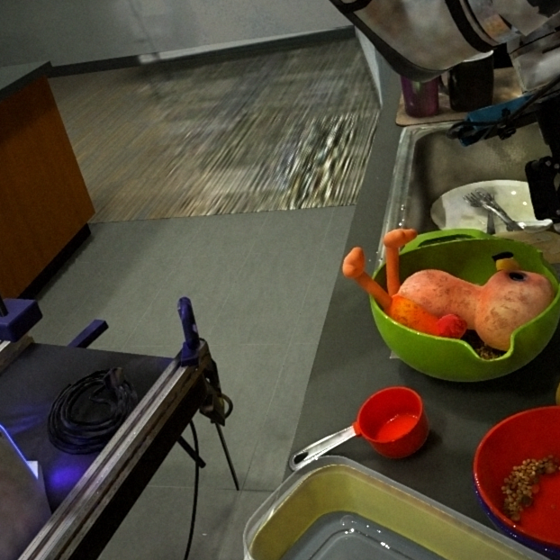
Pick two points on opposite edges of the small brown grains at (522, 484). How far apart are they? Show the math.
Real size: about 2.4 cm
Edge pixels: (509, 475), (534, 493)
Apparent size = sqrt((534 - 509)^2 + (493 - 475)^2) = 31 px
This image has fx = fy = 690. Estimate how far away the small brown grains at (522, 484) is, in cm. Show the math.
Distance from the camera = focal length * real size / apparent size = 690 * 2.4 / 31 = 53.4 cm
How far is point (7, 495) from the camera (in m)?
0.591
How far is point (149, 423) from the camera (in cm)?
70.7
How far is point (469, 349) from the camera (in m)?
0.608
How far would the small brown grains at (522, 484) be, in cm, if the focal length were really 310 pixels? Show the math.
Distance from the camera = focal length * real size / apparent size = 310 * 2.4 / 31 = 24.0 cm
